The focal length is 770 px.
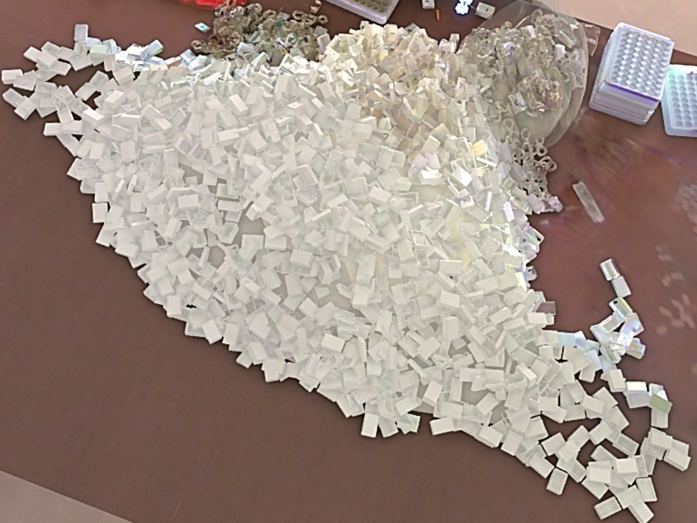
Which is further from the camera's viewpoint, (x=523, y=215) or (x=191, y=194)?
(x=523, y=215)

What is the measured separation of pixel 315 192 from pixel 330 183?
2.5cm

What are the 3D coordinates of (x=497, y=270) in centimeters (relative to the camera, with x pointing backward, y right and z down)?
(-108.4, 21.0, 1.2)

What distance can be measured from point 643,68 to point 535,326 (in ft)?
1.56

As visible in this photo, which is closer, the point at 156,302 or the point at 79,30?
the point at 156,302

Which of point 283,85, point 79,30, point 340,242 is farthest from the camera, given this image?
point 79,30

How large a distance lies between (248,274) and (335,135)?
0.24 meters

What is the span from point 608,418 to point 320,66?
0.66 meters

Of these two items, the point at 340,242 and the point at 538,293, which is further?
the point at 538,293

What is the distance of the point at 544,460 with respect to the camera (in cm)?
103.3

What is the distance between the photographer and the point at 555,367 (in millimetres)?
1054

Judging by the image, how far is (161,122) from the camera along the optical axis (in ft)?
3.66

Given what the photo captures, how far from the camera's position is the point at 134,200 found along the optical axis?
1098mm

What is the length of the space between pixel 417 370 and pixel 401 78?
0.46 metres

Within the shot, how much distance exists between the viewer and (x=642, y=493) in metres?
1.03

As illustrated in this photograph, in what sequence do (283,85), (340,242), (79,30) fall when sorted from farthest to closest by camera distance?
(79,30) → (283,85) → (340,242)

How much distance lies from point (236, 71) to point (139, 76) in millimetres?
156

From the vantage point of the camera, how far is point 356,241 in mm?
1035

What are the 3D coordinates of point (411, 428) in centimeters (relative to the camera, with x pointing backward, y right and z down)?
(-103.7, 8.4, 22.1)

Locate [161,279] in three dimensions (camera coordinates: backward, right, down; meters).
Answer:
(-1.081, -0.261, 0.025)

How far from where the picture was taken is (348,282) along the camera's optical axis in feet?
3.45

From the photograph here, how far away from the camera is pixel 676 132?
49.03 inches

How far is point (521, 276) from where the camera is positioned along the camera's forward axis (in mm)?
1117
